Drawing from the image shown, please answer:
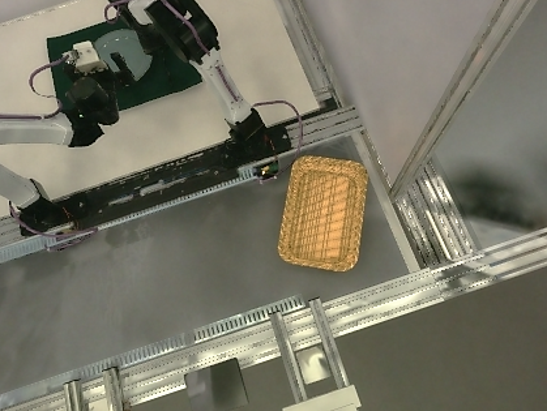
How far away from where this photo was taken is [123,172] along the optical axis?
1177 mm

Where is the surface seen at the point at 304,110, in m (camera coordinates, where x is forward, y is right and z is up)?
(1.184, 0.093, 0.282)

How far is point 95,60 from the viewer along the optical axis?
0.90m

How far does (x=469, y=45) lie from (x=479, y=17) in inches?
1.75

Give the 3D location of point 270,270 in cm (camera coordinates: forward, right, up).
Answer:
(104.4, -0.7, -17.3)

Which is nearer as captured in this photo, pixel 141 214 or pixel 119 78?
pixel 119 78

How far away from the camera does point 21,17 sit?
4.646 feet

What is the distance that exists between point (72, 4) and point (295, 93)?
867mm

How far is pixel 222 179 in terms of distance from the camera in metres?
1.14

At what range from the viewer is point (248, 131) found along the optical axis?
102.4 cm

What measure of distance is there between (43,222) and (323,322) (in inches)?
31.68

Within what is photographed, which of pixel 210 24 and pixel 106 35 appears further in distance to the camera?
pixel 106 35

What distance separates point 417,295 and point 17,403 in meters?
1.05

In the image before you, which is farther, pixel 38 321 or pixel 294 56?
pixel 294 56

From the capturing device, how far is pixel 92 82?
87.3 cm

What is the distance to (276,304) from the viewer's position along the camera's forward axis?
1.01m

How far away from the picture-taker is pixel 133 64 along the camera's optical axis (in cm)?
127.7
